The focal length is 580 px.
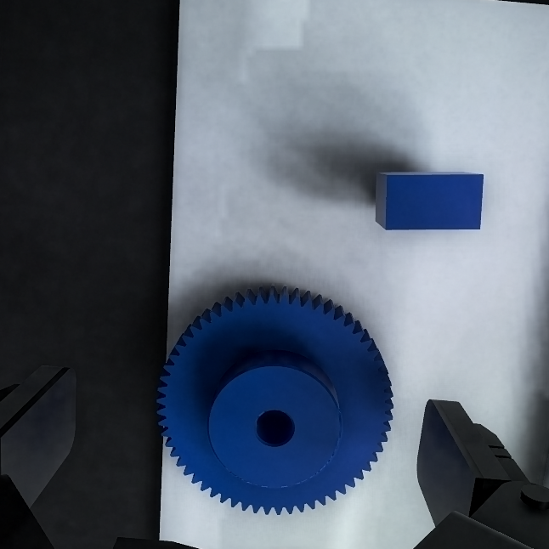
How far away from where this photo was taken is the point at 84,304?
0.549 feet

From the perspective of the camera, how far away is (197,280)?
0.16m

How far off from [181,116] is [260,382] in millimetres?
70

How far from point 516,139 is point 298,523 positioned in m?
0.12

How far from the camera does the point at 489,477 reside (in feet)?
0.34

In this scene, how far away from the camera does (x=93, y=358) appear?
17.1 cm

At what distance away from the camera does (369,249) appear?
155 mm

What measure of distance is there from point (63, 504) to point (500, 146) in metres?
0.16

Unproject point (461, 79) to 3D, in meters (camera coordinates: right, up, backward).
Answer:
(0.047, 0.049, -0.146)

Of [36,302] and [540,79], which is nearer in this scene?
[540,79]

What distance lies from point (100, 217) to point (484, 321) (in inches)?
4.31

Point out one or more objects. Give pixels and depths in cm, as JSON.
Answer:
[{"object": "small blue block", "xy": [448, 206], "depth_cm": 12.6}, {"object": "large blue gear", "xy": [294, 393], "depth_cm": 14.2}]

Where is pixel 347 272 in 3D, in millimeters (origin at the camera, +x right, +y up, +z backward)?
(20, 1, -157)

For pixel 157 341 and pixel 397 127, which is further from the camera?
pixel 157 341

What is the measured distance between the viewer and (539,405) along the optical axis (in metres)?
0.16

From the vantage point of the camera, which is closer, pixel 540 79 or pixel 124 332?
pixel 540 79

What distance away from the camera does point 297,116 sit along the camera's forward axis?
149 millimetres

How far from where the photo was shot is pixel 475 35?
0.14 metres
